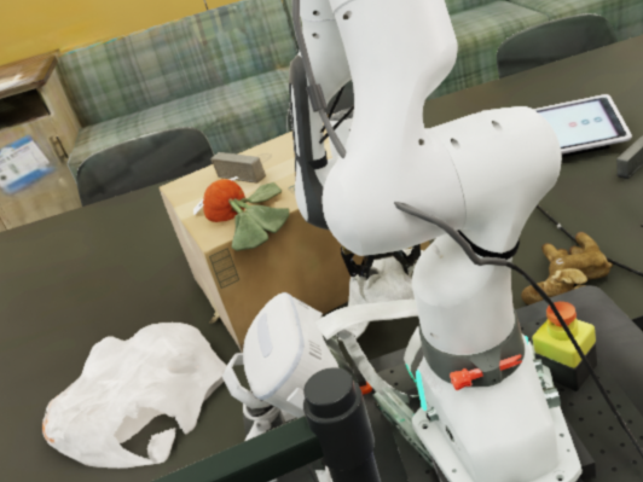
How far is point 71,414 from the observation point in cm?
127.2

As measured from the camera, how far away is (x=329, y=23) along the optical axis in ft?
2.701

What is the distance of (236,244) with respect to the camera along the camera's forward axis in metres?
1.220

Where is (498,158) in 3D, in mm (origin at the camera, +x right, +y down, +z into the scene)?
(171, -80, 635)

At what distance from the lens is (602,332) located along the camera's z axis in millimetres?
978

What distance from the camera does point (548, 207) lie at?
5.034 feet

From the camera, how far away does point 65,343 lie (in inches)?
61.37

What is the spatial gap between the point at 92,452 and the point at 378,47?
0.941 meters

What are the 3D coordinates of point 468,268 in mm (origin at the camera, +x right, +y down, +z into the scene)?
(155, 29, 698)

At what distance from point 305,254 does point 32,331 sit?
75.1cm

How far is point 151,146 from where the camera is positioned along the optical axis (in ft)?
7.277

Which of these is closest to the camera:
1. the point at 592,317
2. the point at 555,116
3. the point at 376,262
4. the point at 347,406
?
the point at 347,406

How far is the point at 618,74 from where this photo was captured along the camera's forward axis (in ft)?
6.663

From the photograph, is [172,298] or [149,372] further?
[172,298]

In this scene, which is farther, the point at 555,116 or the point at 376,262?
the point at 555,116

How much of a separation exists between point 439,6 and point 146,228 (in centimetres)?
145.4

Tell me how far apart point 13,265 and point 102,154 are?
0.469 m

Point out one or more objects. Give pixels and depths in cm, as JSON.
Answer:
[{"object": "white plastic bag", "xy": [161, 384], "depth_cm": 127.0}, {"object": "red-orange plush", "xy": [216, 207], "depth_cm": 127.6}, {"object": "gray rectangular block", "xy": [241, 166], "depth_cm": 140.8}, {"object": "vr headset", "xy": [277, 361], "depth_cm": 76.9}, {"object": "brown plush moose", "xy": [567, 267], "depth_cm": 126.9}]
